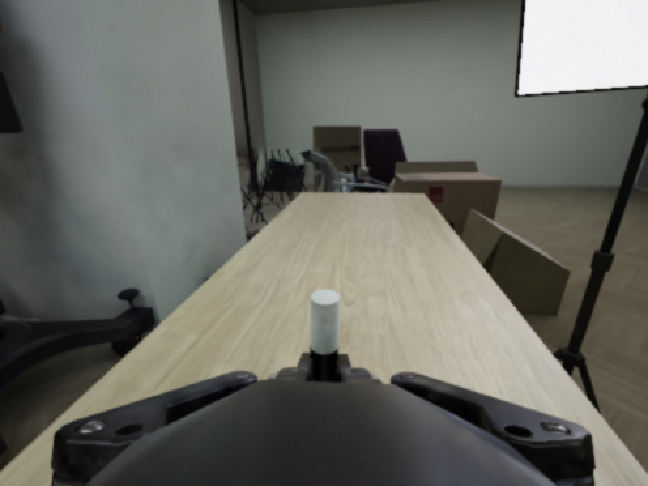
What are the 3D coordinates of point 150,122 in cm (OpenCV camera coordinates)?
(-75.1, -52.4, 128.6)

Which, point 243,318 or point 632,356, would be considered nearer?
point 243,318

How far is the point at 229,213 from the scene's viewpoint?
79.55 inches

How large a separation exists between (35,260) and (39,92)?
769mm

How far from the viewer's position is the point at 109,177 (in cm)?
116.9

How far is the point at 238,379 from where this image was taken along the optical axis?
10.8 centimetres

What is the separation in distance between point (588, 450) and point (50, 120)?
1607 mm

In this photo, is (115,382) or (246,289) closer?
(115,382)

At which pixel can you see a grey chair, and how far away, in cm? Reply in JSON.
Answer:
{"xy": [328, 171], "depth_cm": 184.1}

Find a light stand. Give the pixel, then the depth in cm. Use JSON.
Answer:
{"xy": [600, 263], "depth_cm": 63.0}

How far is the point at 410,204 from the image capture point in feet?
3.437

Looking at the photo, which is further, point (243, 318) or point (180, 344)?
point (243, 318)

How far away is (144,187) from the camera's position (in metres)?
1.267

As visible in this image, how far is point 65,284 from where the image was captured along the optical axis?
141.6cm

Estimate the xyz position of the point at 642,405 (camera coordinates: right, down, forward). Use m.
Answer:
(1.144, 0.585, 1.062)

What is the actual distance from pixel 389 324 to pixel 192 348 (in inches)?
10.26

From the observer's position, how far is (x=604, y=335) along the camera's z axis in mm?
1419

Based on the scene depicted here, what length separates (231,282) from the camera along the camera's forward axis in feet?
1.752

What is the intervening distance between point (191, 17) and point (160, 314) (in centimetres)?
150.5
